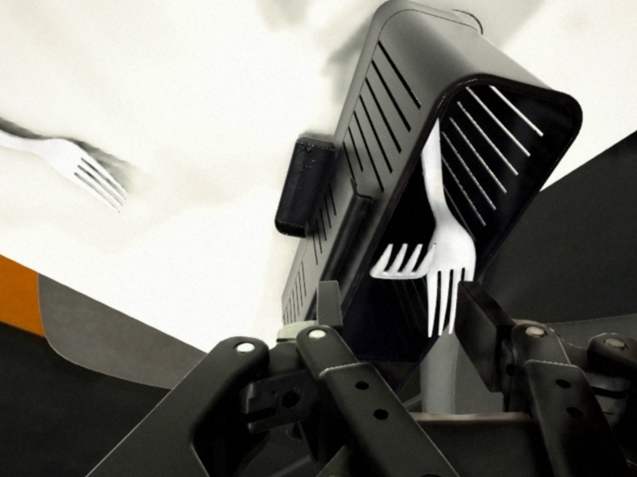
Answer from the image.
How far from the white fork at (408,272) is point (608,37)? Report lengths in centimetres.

Approximately 19.6 cm

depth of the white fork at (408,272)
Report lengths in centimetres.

Approximately 19.7 cm

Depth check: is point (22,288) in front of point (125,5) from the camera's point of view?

No

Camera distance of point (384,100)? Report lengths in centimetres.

Approximately 20.2 cm

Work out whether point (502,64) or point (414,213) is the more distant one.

Point (414,213)

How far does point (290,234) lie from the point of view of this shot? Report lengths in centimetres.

Approximately 31.8 cm

